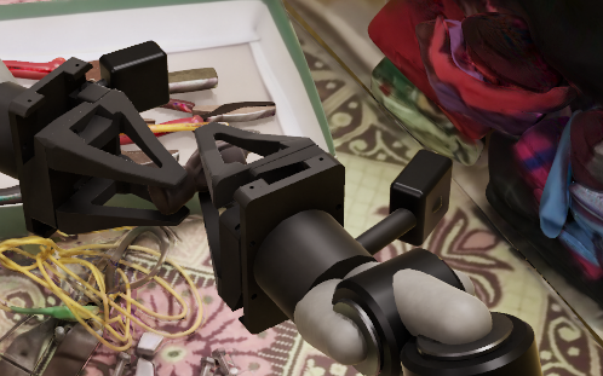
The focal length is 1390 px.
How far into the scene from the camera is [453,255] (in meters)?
1.127

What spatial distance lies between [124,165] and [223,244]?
0.085 m

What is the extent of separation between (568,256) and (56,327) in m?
0.402

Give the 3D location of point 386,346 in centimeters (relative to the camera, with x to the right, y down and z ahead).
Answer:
(4.1, 7.7, 66.9)

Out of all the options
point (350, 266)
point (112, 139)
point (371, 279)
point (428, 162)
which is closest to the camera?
point (371, 279)

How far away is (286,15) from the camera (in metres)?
1.255

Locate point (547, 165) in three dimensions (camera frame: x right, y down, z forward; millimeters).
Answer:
(195, -18, 1104)

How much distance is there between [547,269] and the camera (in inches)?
45.07

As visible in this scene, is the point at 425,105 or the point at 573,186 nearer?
the point at 573,186

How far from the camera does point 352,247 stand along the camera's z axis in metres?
0.746

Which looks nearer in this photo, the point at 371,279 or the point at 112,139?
the point at 371,279

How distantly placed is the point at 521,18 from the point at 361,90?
6.55 inches

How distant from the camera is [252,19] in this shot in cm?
128.8

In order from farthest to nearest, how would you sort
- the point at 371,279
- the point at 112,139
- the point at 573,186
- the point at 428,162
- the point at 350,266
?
the point at 573,186, the point at 112,139, the point at 428,162, the point at 350,266, the point at 371,279

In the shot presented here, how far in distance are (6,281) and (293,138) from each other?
1.197 ft

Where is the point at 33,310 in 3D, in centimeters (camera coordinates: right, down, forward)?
(-19.8, 9.0, 101.5)

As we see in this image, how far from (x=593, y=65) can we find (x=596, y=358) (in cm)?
22.5

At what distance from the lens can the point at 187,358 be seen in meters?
1.026

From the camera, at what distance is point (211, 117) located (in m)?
1.192

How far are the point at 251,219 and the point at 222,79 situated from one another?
52.2 centimetres

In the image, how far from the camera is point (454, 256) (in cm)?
112.6

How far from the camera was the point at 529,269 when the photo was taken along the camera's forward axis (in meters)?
1.123
